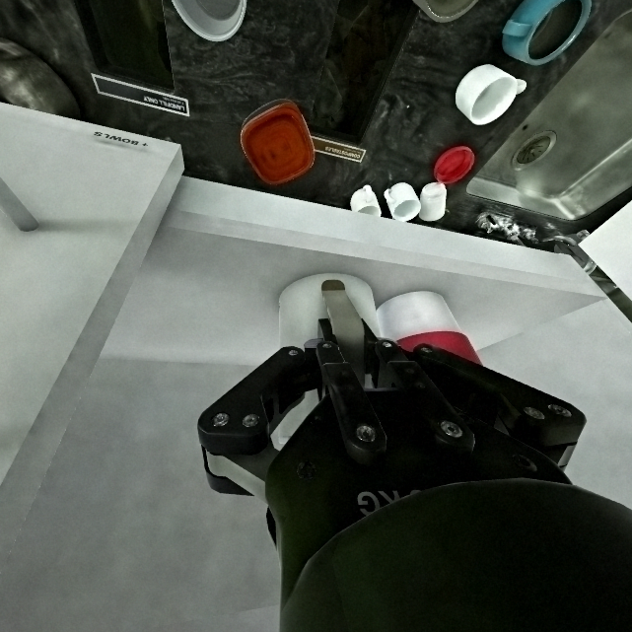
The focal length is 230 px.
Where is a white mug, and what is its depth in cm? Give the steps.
Position in the image: (473, 101)
Opposite edges: (466, 74), (506, 108)
Size in pixels = sqrt((506 - 466)**2 + (108 - 74)**2) = 52 px
Actual size ~ 10.9 cm
Distance = focal length * actual size / size in pixels = 230 * 10.9 / 52 = 48.2 cm
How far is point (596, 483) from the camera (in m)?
0.24
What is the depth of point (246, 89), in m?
0.50
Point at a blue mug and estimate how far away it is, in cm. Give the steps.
Position in the image: (560, 25)
Opposite edges: (519, 4), (572, 42)
Size in pixels = sqrt((572 - 519)**2 + (42 - 4)**2) = 65 px
Actual size ~ 11.3 cm
Distance = focal length * actual size / size in pixels = 230 * 11.3 / 65 = 40.0 cm
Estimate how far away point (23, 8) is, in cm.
40.4
